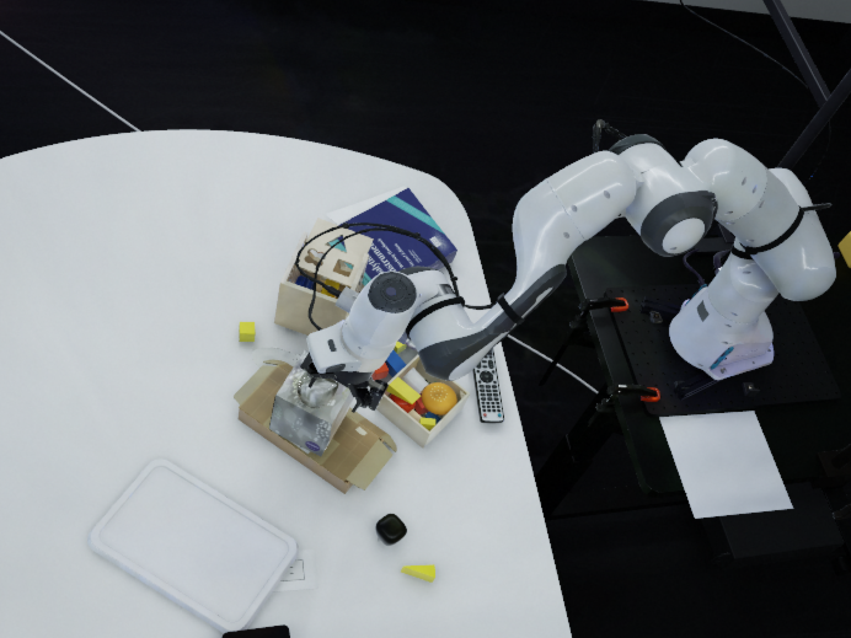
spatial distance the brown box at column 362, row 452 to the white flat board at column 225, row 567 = 1.1 ft
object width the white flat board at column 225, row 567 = 0.7 ft
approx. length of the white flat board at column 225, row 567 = 1.0 ft
